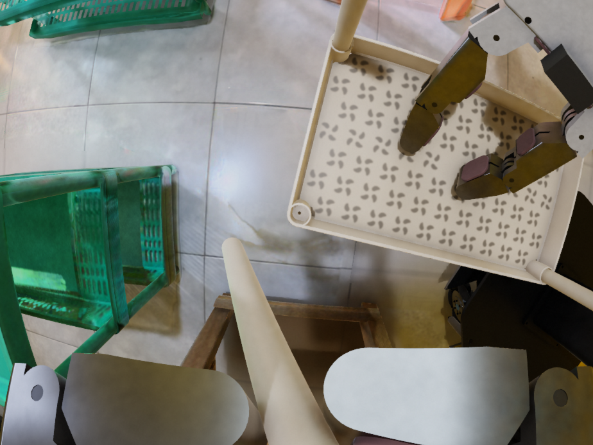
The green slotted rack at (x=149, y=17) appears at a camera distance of 70.7cm.
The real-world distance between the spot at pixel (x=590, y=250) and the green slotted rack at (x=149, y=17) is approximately 128.8cm.
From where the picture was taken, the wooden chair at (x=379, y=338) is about 72.2cm away.
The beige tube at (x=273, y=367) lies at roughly 9.6cm from the camera.
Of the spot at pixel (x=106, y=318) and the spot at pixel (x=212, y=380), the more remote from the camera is the spot at pixel (x=106, y=318).
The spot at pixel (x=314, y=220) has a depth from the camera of 33.3cm.
